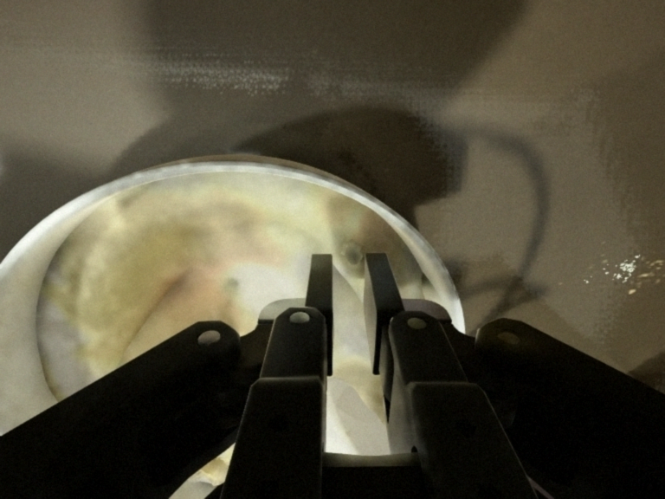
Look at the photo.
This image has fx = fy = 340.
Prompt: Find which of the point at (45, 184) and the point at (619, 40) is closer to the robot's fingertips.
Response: point at (45, 184)

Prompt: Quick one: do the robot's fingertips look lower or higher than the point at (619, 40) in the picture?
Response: Lower.

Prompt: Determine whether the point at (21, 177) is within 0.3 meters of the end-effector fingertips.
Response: Yes.

